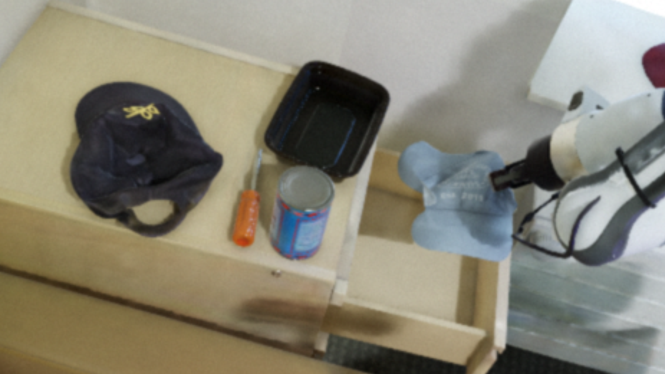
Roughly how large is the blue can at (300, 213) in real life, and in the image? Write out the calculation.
True size ≈ 13.3 cm
Edges: (293, 260), (309, 167)
Apparent size = √((309 − 293)² + (260 − 167)²) = 94 px
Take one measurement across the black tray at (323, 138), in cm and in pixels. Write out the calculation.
True size ≈ 15.3 cm
Edges: (281, 101), (373, 142)
Apparent size = √((373 − 281)² + (142 − 101)²) = 101 px
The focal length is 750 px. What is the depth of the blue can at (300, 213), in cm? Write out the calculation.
Distance = focal length × true size / apparent size = 750 × 13.3 / 94 = 106.1 cm
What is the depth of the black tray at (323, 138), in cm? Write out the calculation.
Distance = focal length × true size / apparent size = 750 × 15.3 / 101 = 113.6 cm
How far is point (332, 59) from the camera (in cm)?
134.0
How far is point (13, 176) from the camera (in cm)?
100.7
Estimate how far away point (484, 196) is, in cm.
108.1
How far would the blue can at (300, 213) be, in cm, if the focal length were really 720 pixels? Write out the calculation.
Distance = focal length × true size / apparent size = 720 × 13.3 / 94 = 101.9 cm
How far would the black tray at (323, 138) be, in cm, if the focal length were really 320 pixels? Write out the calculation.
Distance = focal length × true size / apparent size = 320 × 15.3 / 101 = 48.5 cm
